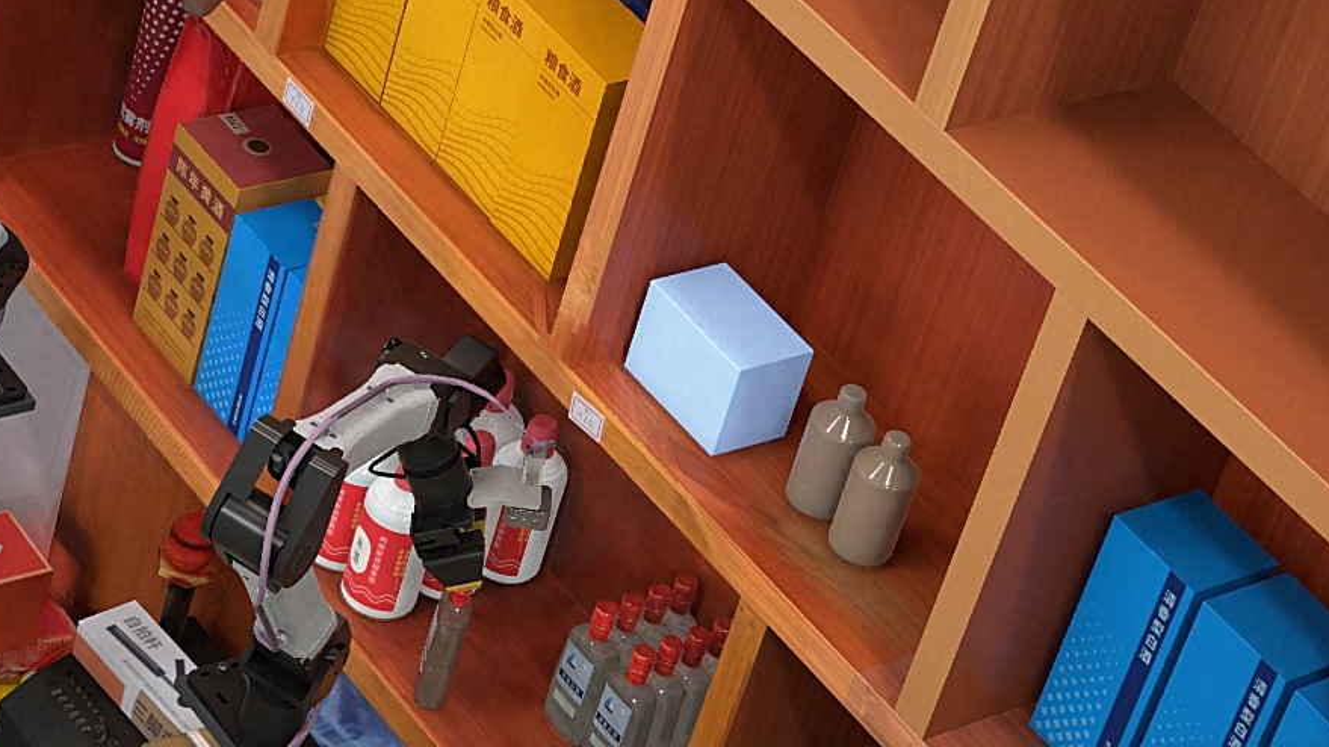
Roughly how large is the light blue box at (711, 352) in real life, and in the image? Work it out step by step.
Physical size ≈ 17.8 cm
Edges: (648, 289), (787, 428)
Apparent size = √((787 − 648)² + (428 − 289)²) = 197 px
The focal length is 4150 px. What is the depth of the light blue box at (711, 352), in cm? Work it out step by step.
Distance = focal length × physical size / apparent size = 4150 × 17.8 / 197 = 375.0 cm
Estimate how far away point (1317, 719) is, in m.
3.238
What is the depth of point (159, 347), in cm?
441.1
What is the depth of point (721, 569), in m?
3.624
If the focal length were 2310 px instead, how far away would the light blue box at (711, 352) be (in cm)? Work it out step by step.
Distance = focal length × physical size / apparent size = 2310 × 17.8 / 197 = 208.7 cm
